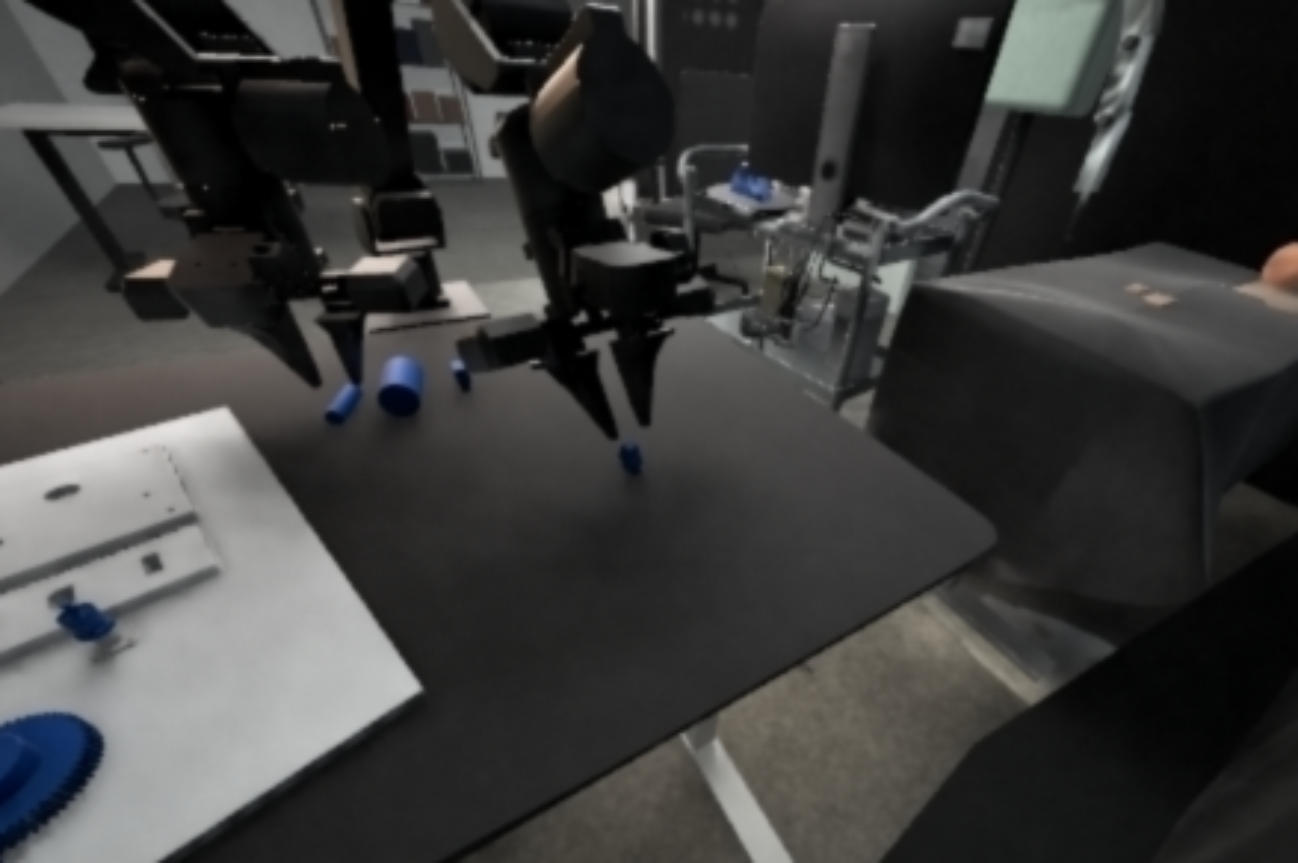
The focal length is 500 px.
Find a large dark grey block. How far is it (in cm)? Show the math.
Pixel: (1021, 432)
Endpoints: (914, 282), (1220, 496)
Size in pixels = sqrt((1220 - 914)^2 + (496 - 282)^2) = 373 px
Actual size: about 66.9 cm
Depth = focal length * actual size / size in pixels = 500 * 66.9 / 373 = 89.7 cm
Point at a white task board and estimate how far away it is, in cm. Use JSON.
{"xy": [202, 684], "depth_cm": 25.6}
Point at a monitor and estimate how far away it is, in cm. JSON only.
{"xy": [906, 101], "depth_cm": 99.4}
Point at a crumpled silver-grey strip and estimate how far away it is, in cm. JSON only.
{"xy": [1104, 116], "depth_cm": 140.6}
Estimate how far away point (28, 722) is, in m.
0.227
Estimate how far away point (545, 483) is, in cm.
40.6
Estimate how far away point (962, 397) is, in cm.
105.5
